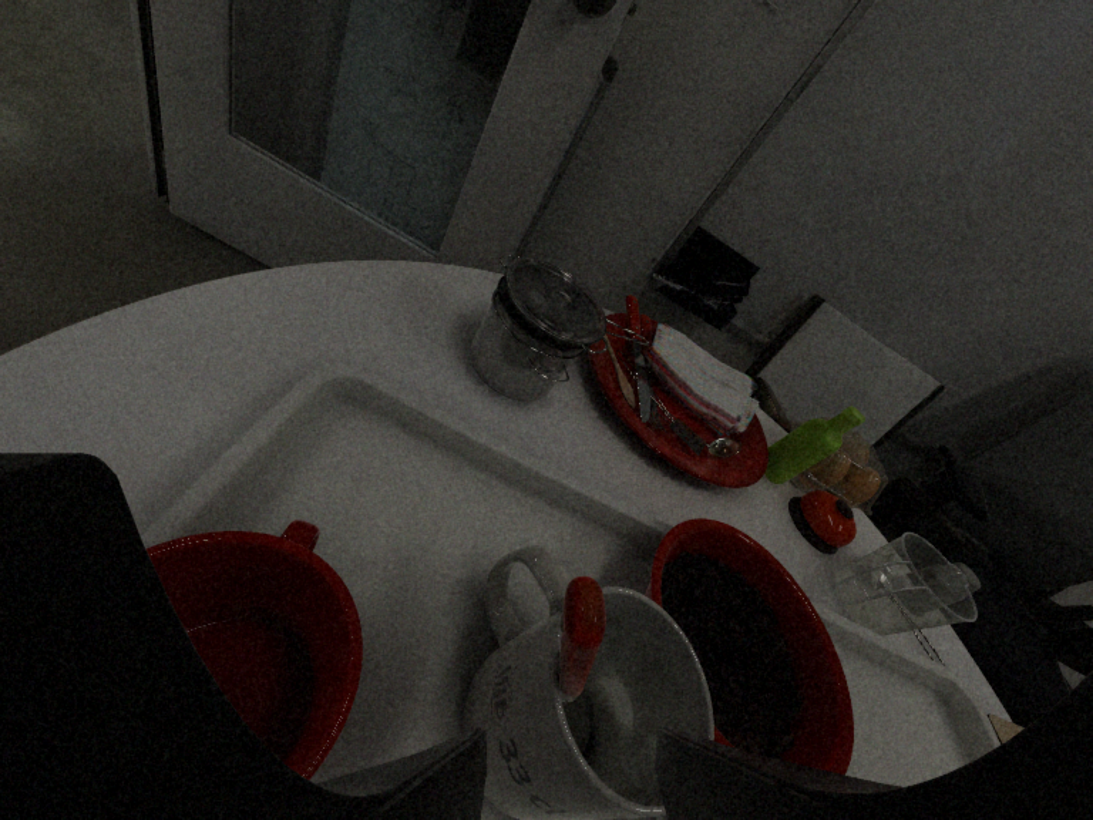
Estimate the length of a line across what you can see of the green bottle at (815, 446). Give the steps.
Real span ≈ 4.5 cm
Edges: (801, 424), (823, 459)
Apparent span = √((823 - 801)² + (459 - 424)²) = 41 px
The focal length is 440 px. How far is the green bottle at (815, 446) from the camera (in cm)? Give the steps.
Depth = focal length · real span / apparent span = 440 · 4.5 / 41 = 48.3 cm
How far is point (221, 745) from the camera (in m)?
0.03
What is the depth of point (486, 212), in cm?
110.1
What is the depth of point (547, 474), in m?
0.33
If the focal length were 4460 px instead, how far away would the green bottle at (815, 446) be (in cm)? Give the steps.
Depth = focal length · real span / apparent span = 4460 · 4.5 / 41 = 489.5 cm
